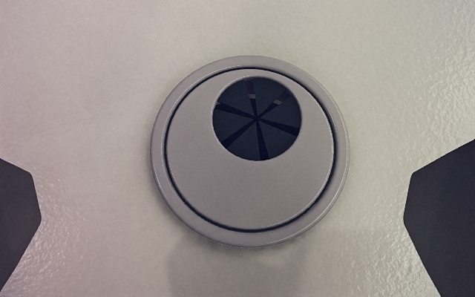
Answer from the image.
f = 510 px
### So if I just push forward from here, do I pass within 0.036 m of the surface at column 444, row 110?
No

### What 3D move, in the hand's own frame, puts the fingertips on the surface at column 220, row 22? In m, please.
Left by 0.003 m / up by 0.013 m / forward by 0.081 m

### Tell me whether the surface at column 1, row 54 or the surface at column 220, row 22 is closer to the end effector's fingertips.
The surface at column 220, row 22

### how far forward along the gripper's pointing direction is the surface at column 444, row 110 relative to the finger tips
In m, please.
0.059 m

